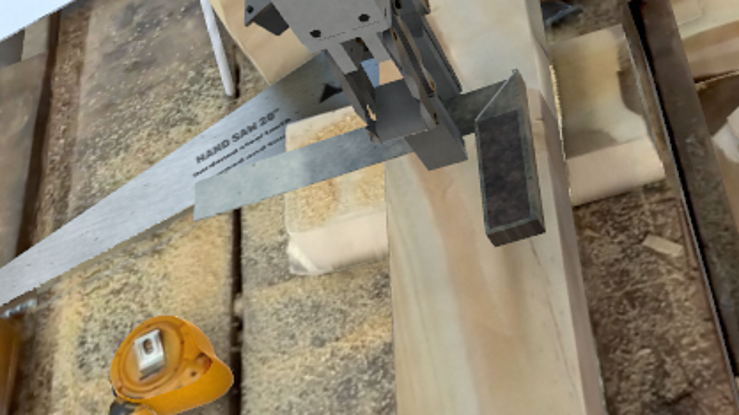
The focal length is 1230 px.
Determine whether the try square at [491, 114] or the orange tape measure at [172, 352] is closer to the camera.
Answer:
try square
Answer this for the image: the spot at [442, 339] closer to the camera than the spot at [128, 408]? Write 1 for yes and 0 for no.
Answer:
1
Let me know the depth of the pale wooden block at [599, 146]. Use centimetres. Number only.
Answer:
73.5
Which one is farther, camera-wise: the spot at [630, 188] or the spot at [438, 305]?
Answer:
spot at [630, 188]
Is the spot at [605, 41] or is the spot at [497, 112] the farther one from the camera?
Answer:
spot at [605, 41]
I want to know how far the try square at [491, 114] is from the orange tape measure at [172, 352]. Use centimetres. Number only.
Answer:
28.0
